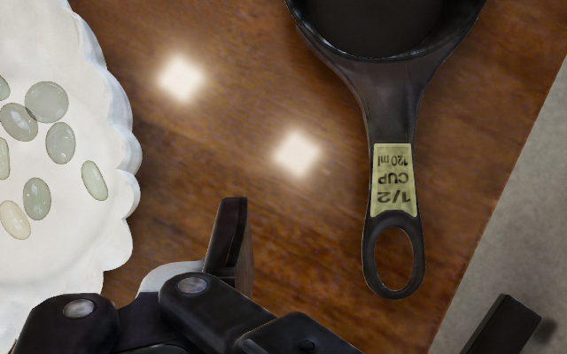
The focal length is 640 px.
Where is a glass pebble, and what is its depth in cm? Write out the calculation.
Pixel: (12, 123)
Opposite edges: (4, 105), (32, 139)
Apparent span = √((32 − 4)² + (139 − 105)²) = 44 px
Real span ≈ 1.7 cm
Distance from the camera = focal length × real span ÷ apparent span = 640 × 1.7 ÷ 44 = 24.7 cm
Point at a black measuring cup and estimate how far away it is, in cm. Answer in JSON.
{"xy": [399, 67], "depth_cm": 23.7}
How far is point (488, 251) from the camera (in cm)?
102.3
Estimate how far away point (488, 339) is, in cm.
90.2
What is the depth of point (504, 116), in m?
0.274
